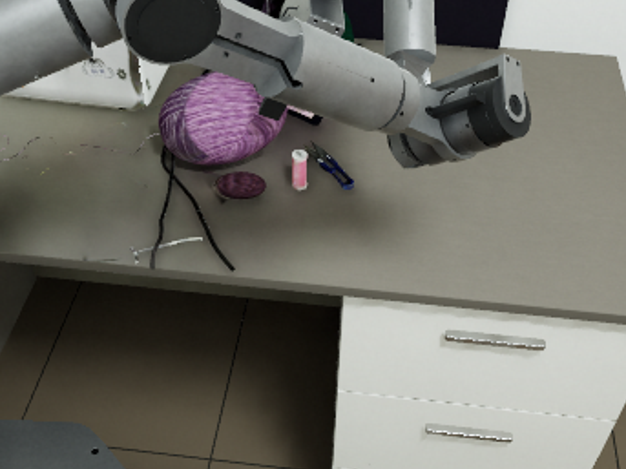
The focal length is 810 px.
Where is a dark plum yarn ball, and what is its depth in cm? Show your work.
Location: (225, 185)
Opposite edges: (213, 185), (266, 185)
Size in the image = 266 - 213 = 53 px
Actual size ≈ 7.2 cm
Distance from the camera = focal length × actual size / size in the image = 810 × 7.2 / 53 = 110.0 cm
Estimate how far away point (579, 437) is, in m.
1.21
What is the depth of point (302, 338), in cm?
188.1
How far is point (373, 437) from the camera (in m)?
1.28
